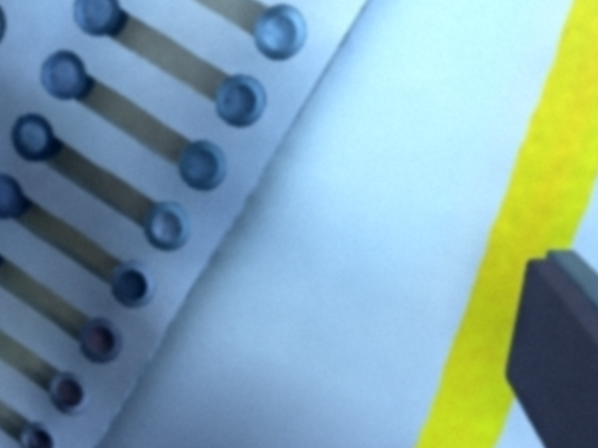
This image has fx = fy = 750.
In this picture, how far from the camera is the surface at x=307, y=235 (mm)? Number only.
164
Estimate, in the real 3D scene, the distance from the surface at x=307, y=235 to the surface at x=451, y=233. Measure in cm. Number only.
3.0
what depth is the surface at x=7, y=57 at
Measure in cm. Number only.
16.3
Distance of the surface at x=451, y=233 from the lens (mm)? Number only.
160
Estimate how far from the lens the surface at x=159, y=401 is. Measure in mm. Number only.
175
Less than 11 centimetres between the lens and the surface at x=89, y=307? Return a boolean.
false
